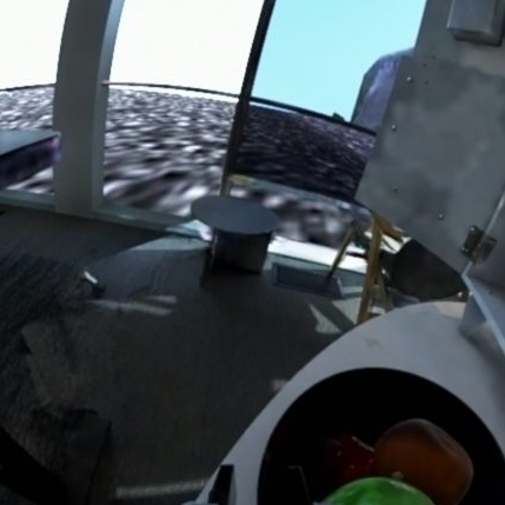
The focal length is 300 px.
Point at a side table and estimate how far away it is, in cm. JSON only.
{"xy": [238, 231], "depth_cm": 129.7}
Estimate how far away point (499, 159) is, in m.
0.290
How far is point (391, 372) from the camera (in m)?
0.185
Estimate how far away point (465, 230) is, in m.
0.356
